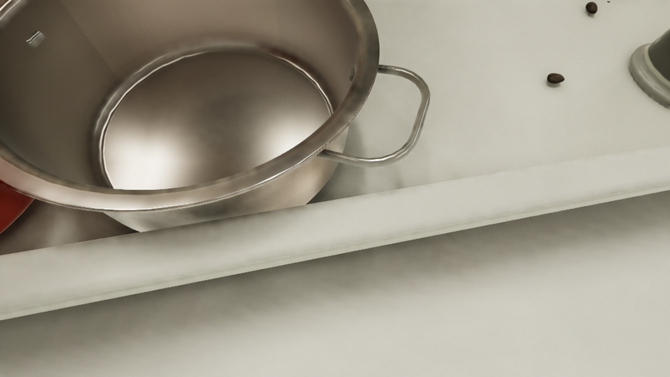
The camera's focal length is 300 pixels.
direct distance the surface at <497, 145>–the surface at <407, 22>: 77 mm
camera-nearest of the surface at <30, 261> and the surface at <497, 145>: the surface at <30, 261>
the surface at <510, 241> compared to the surface at <407, 22>, nearer: the surface at <510, 241>
far object the surface at <403, 35> vs the surface at <230, 237>: the surface at <403, 35>
the surface at <622, 91> depth from viewpoint: 133 mm
